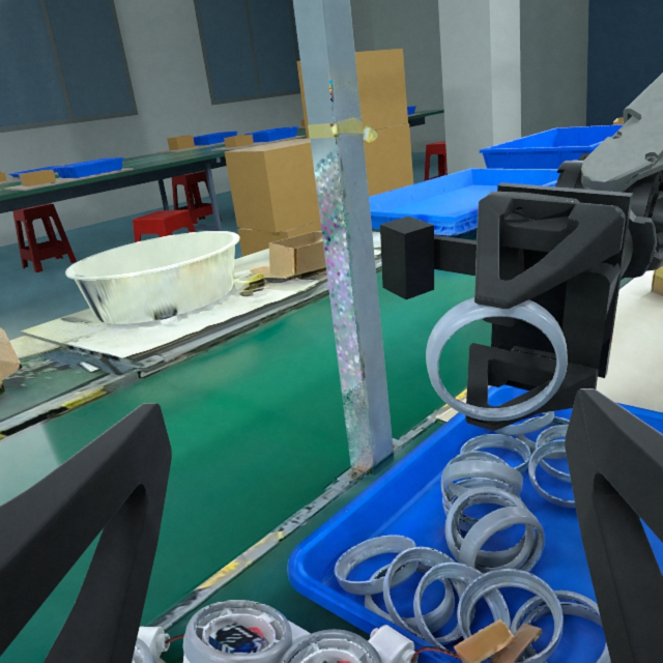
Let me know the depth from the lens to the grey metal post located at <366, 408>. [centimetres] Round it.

about 55 centimetres

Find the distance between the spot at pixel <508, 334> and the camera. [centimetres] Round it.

about 37 centimetres

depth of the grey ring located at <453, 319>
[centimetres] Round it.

about 27 centimetres

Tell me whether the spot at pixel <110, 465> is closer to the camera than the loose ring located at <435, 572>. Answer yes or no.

yes

